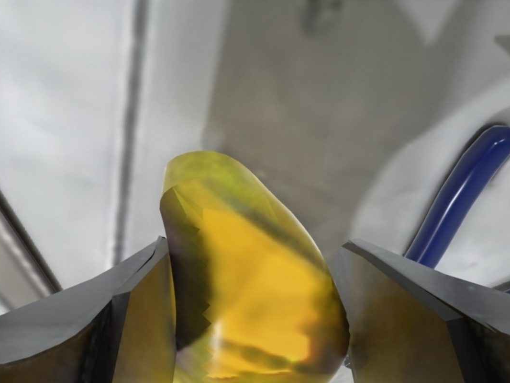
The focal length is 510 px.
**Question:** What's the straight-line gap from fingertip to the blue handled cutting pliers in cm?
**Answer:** 5.6

